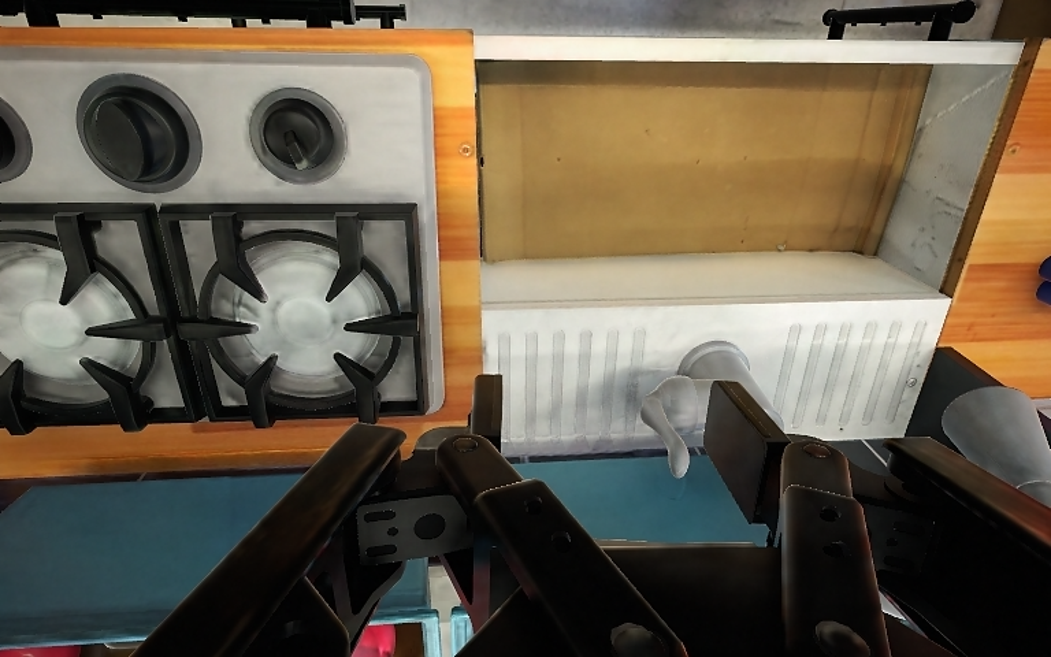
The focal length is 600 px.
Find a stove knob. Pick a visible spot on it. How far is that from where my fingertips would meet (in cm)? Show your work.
Where the fingertips would meet: at (602, 400), depth: about 17.3 cm
Stove knob: at (126, 121), depth: about 29.0 cm
Ahead = object depth - fingertip depth = 29.0 - 17.3 = 11.7 cm
Right of the fingertips: about -21.4 cm
Down from the fingertips: about -12.0 cm
Straight-line distance = sqrt(ahead^2 + right^2 + down^2) = sqrt(11.7^2 + (-21.4)^2 + (-12.0)^2) = 27.2 cm
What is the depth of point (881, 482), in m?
0.124
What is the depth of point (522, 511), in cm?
9.4
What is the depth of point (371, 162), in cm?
32.9
